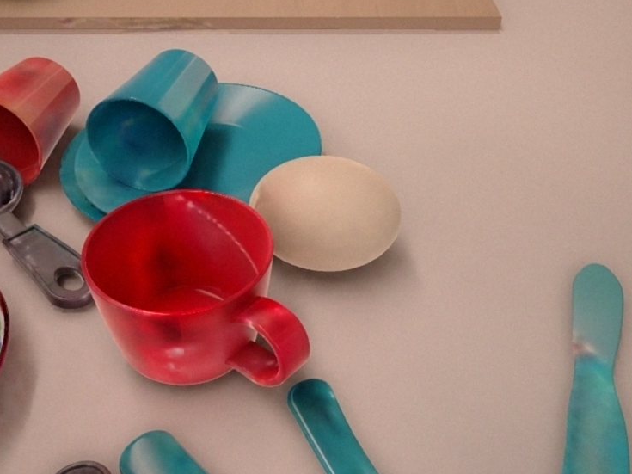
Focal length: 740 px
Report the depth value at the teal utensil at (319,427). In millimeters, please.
223 millimetres

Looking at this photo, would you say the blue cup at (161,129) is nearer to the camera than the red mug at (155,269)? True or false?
False

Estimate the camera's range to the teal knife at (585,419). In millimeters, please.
226 millimetres

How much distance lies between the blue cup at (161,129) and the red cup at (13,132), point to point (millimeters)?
70 millimetres

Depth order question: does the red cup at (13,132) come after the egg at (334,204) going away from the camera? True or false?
True

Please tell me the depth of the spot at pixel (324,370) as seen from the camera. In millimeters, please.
243 millimetres

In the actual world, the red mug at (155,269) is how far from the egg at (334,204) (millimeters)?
67 millimetres

